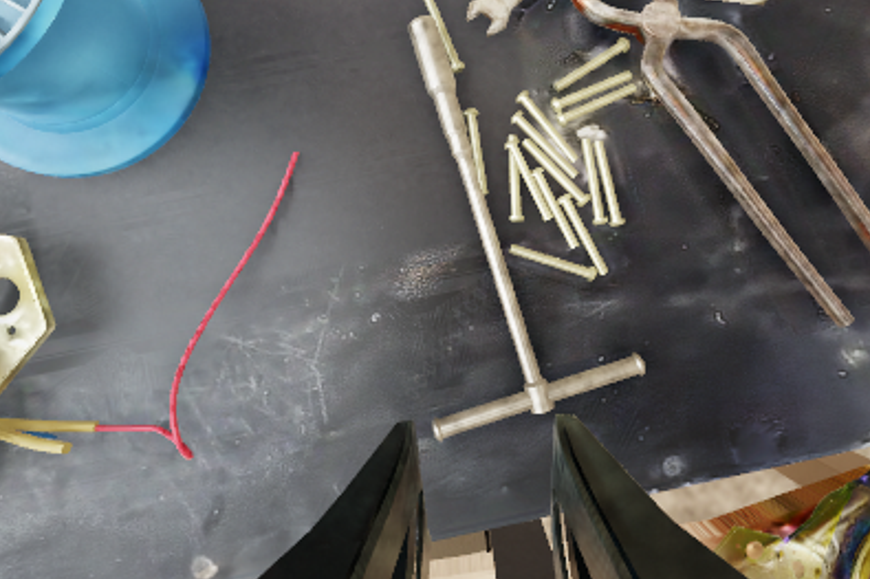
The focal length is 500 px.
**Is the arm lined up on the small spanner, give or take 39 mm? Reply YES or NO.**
NO.

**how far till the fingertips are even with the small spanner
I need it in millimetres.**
196 mm.

